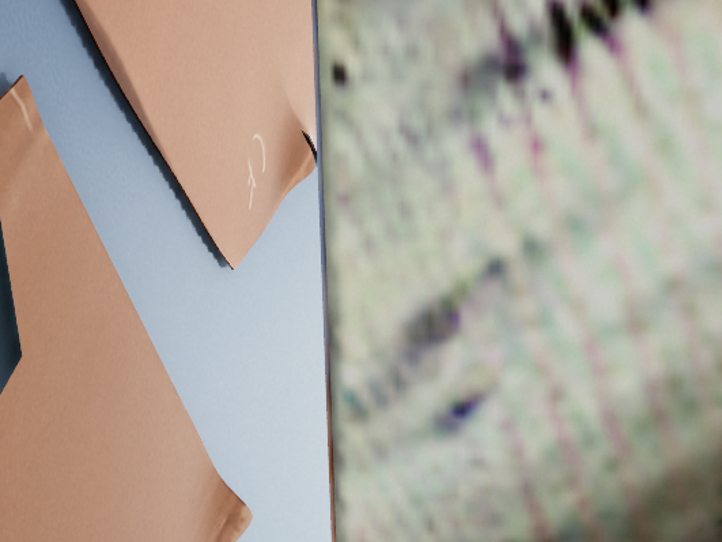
The camera's distance to the point at (216, 147) comes out to 50.7 cm.
From the camera's viewpoint, the farther of the point at (405, 283) and the point at (250, 131) is the point at (250, 131).
The camera's distance to the point at (645, 45) comes out to 6.6 cm.
The direct distance between the point at (422, 450) and the point at (78, 55) works out to 36.3 cm.
In the real scene, the point at (250, 131) and the point at (216, 147) are separated by 3.1 cm, point to point.
Along the camera's viewing axis, the point at (185, 519) is 49.3 cm out.
